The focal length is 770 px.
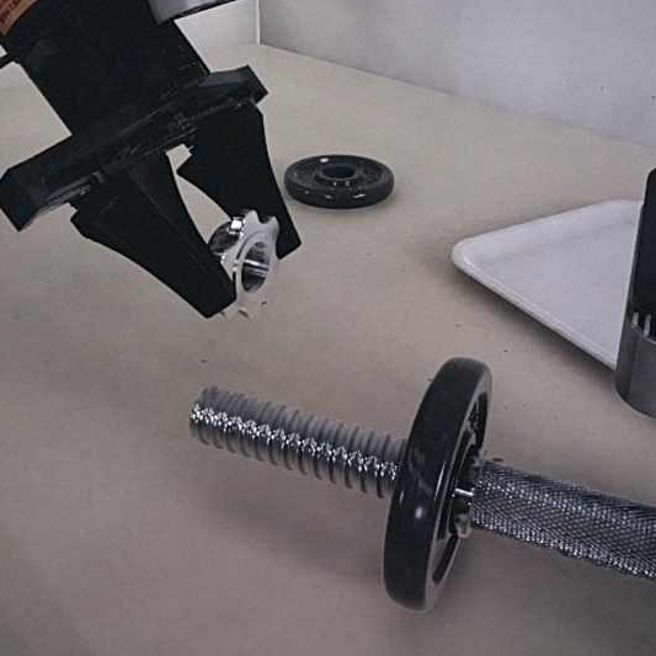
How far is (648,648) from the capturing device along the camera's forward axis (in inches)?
11.26

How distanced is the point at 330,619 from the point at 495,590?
0.217 feet

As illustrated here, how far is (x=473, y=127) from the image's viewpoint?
0.795 m

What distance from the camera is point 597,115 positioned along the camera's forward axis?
2.544 feet

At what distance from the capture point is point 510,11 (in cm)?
80.6

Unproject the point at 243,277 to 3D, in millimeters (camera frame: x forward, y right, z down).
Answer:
(381, -42, -25)

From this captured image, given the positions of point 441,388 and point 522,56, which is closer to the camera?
point 441,388

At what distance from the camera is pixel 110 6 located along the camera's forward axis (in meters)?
0.314

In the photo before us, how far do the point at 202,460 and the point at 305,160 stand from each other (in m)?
0.365

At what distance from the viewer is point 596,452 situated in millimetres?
375

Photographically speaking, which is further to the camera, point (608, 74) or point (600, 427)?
point (608, 74)

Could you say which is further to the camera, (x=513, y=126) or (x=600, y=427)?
(x=513, y=126)

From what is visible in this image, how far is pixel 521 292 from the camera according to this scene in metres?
0.496

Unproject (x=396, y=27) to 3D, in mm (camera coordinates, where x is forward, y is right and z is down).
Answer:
(922, 83, -362)

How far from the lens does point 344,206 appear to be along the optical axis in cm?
60.8

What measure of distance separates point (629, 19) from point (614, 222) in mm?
255

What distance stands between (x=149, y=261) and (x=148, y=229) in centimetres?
1.5
